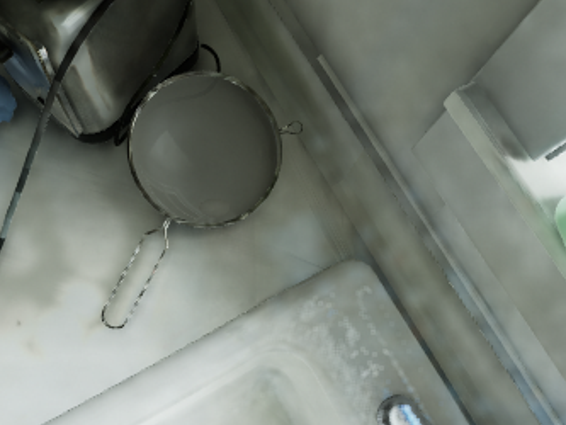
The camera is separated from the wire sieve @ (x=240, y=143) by 0.583 m.
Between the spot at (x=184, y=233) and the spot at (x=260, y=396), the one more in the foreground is the spot at (x=184, y=233).
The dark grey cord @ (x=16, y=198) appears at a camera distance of 0.464 m.
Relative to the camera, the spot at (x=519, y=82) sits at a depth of 0.333 m.
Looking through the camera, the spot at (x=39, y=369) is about 0.442 m away.
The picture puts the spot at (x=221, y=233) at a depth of 0.551 m.
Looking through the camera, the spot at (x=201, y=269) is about 0.526 m away.
